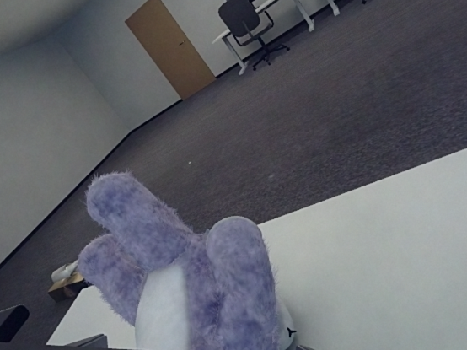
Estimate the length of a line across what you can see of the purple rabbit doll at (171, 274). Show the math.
Physical span ≈ 19.8 cm
Opposite edges: (90, 240), (294, 327)
Span in pixels = sqrt((294 - 90)^2 + (327 - 240)^2) = 222 px
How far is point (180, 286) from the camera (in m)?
0.26
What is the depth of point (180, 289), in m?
0.25
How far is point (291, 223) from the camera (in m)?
0.41
